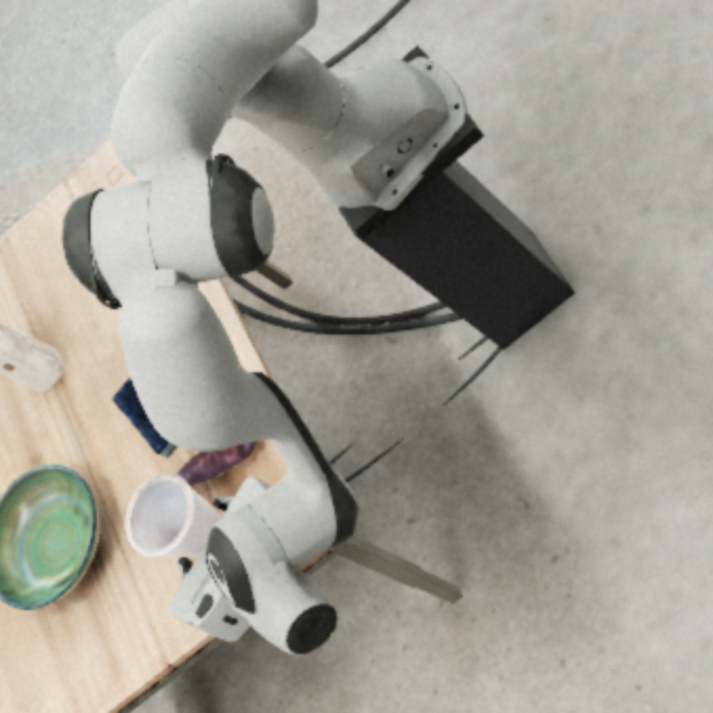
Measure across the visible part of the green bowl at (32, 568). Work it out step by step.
True size ≈ 20.1 cm
Opposite edges: (41, 464), (41, 607)
Size in pixels = 607 - 464 = 143 px
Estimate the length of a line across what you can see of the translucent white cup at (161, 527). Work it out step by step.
True size ≈ 10.7 cm
Opposite edges: (137, 552), (197, 492)
Size in pixels = √((197 - 137)² + (552 - 492)²) = 85 px
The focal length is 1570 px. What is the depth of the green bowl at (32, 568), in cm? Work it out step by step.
Depth = focal length · true size / size in pixels = 1570 · 20.1 / 143 = 220.7 cm
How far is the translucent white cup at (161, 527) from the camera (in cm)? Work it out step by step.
Depth = focal length · true size / size in pixels = 1570 · 10.7 / 85 = 197.6 cm
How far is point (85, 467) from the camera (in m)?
2.205
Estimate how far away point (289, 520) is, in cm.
176.4
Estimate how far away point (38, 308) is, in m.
2.347
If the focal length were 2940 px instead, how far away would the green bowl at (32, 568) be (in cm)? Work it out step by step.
Depth = focal length · true size / size in pixels = 2940 · 20.1 / 143 = 413.2 cm
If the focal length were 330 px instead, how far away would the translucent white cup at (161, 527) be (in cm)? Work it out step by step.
Depth = focal length · true size / size in pixels = 330 · 10.7 / 85 = 41.5 cm
